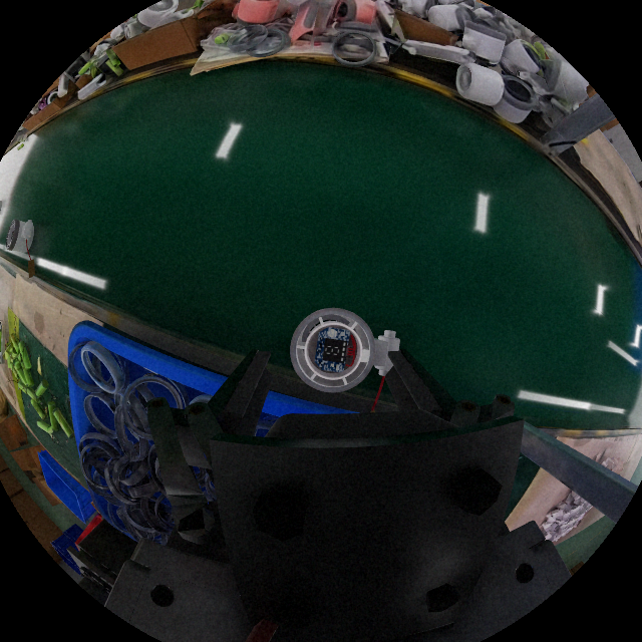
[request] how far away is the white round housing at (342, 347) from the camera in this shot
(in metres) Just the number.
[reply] 0.170
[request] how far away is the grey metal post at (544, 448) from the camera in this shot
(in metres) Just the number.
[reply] 0.155
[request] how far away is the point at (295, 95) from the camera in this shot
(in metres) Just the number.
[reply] 0.207
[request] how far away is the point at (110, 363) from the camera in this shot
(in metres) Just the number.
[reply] 0.166
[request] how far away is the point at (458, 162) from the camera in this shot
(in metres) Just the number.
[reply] 0.210
